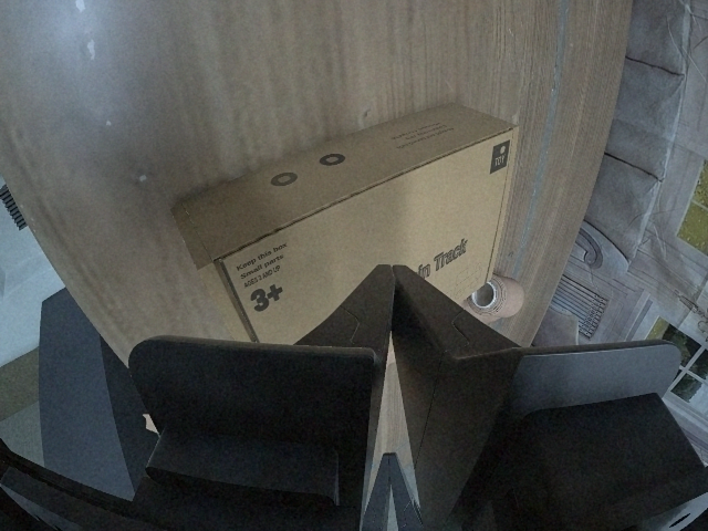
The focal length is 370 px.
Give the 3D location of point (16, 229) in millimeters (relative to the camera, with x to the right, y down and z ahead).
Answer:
(-634, -67, 482)

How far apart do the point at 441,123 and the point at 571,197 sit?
0.421 metres

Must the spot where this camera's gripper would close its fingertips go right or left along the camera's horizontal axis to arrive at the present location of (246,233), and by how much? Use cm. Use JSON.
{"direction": "left", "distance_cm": 5.6}

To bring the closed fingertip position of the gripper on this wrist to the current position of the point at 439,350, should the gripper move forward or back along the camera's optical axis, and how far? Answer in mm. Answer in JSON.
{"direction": "back", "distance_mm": 50}

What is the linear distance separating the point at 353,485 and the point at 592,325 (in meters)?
0.905

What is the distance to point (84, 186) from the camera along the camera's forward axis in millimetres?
142

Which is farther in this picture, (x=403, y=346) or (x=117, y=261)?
(x=117, y=261)

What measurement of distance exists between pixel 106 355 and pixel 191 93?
0.495 meters

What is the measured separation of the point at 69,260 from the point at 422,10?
0.255 meters

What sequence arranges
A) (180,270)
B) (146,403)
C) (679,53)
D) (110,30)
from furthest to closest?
(679,53)
(180,270)
(110,30)
(146,403)

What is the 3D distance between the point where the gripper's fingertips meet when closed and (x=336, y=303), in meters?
0.092

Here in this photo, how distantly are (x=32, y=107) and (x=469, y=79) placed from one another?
28.3 centimetres

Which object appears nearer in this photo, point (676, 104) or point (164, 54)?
point (164, 54)

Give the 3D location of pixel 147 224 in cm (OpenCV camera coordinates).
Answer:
(-10.9, -2.2, 17.3)

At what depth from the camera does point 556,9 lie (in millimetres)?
264

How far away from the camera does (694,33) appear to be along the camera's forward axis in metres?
0.285

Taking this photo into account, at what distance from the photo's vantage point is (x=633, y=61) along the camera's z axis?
1.327 feet

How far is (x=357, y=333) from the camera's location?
2.51 inches

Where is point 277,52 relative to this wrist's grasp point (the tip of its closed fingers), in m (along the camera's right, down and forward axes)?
(-0.050, -0.114, 0.055)

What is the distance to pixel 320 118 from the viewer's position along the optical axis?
202 mm

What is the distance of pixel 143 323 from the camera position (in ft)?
0.661

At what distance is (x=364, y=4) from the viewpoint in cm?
17.4

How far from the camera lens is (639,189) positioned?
50.8 cm

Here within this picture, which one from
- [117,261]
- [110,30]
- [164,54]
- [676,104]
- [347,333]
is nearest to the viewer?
[347,333]

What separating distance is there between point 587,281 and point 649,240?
193mm

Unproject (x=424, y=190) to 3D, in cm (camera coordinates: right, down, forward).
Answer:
(3.7, -4.0, 19.0)

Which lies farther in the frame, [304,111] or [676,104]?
[676,104]
